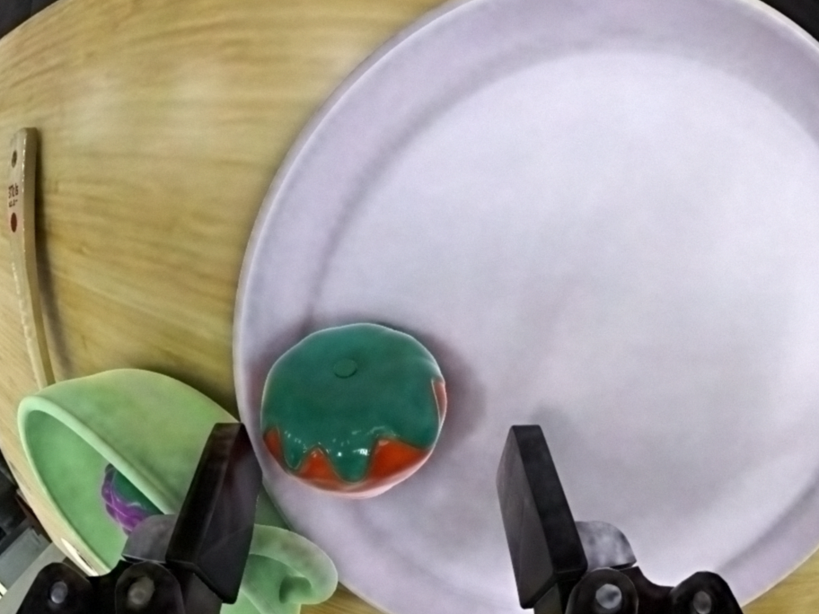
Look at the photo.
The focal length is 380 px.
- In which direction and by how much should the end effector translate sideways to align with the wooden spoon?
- Left 7.3 inches.
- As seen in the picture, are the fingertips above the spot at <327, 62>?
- No.
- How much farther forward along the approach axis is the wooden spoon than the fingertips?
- 2.4 inches.
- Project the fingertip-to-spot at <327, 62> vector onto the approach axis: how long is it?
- 1.9 inches.
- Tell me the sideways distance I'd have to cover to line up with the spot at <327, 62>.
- Left 0.5 inches.
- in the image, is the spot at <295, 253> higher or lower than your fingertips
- Higher.
